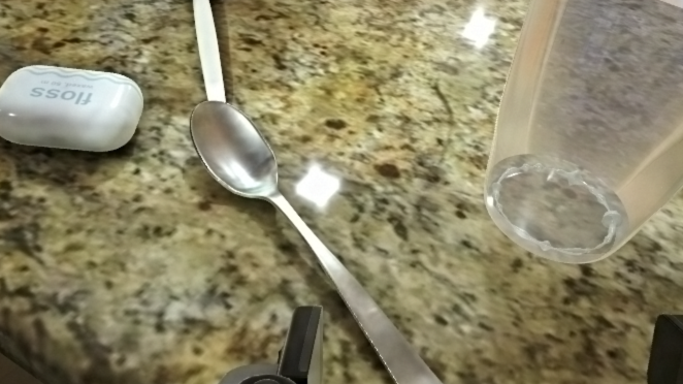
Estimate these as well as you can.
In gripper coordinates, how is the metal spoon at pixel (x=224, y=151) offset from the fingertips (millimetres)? left by 99 mm, up by 31 mm, forward by 113 mm
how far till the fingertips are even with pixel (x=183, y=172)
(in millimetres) 103 mm
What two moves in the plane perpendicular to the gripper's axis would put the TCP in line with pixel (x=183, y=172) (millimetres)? left by 116 mm, up by 23 mm
